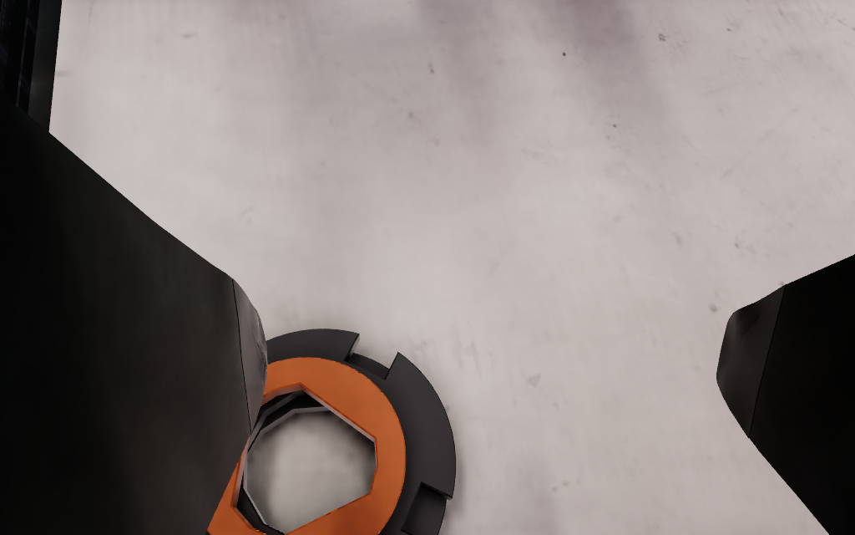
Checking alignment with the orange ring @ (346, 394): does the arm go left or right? left
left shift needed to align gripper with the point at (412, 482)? yes
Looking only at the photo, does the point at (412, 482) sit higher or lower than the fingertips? lower
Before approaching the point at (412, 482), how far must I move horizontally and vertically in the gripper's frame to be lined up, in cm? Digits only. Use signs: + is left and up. (1.3, -6.3)
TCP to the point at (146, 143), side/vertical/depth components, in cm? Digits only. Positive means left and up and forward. (9.7, 0.0, 10.8)
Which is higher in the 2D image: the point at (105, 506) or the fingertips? the fingertips
